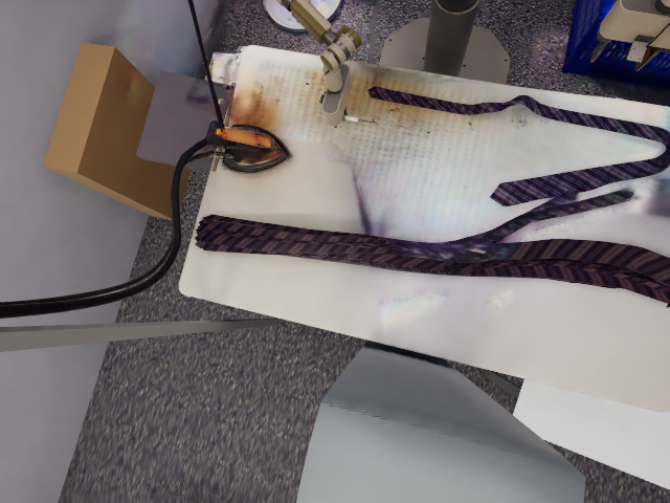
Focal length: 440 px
For this image, is the purple striped necktie at (522, 187) less than 3 m away from the camera? True or false?
true
Which sits closer to the camera, the point at (399, 63) or the dark clothes iron at (242, 153), in this frame? Reply in plain English.
For the point at (399, 63) versus the dark clothes iron at (242, 153), closer to the camera is the dark clothes iron at (242, 153).
Which one is closer to the lens, the point at (59, 37) or the point at (397, 381), in this image? Reply in plain English.
Checking the point at (59, 37) against the point at (397, 381), the one with less depth is the point at (397, 381).
Report the depth difference of the point at (267, 13) with respect to the point at (281, 281). Use metres. Roughly is fine. Reply in plain English.
Along the optical axis, the point at (267, 13) is offset behind the point at (281, 281) by 1.2 m.
